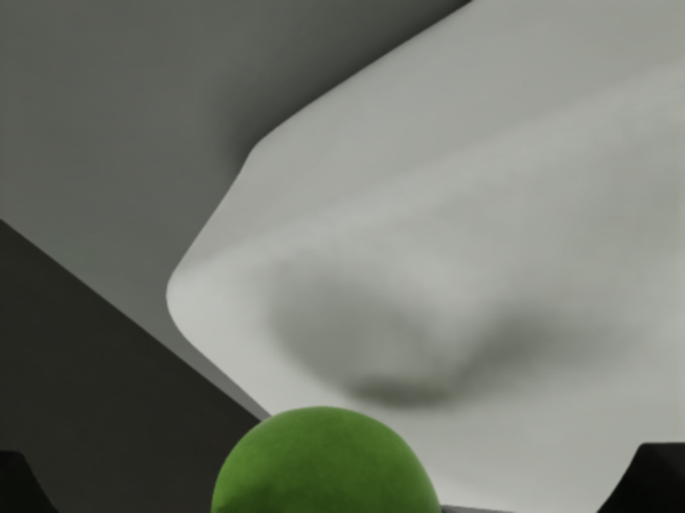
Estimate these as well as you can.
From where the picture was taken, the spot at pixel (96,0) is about 19.8 centimeters away.
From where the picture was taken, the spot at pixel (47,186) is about 30.6 centimeters away.
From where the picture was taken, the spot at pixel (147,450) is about 55.2 centimeters away.
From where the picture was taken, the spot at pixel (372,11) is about 16.4 centimeters away.
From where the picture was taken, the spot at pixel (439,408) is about 15.9 centimeters away.
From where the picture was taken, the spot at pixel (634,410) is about 12.6 centimeters away.
